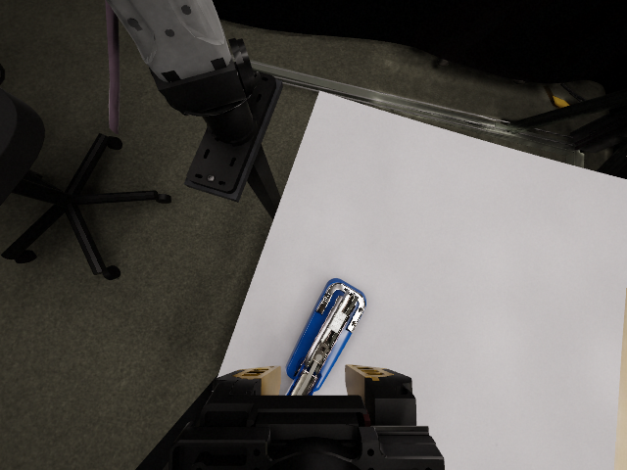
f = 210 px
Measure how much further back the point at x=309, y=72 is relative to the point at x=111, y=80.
91cm.
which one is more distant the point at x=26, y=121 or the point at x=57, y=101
The point at x=57, y=101.
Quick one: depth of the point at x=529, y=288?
30cm.
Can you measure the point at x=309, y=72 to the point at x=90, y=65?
110cm.
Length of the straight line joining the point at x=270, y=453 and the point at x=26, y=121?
88cm.
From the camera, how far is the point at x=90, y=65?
107cm.
